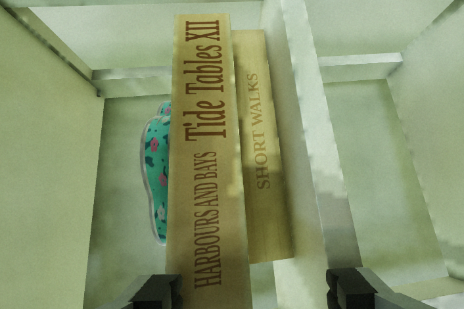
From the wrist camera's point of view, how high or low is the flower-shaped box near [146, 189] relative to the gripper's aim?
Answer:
Up 3.0 centimetres.
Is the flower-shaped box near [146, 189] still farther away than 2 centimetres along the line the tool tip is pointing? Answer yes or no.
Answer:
Yes.
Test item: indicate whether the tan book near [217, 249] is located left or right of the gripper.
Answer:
Left.
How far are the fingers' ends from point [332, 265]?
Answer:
3.8 centimetres.
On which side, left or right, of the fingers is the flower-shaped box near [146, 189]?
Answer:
Left.
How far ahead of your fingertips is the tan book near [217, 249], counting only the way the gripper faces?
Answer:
2.4 centimetres.
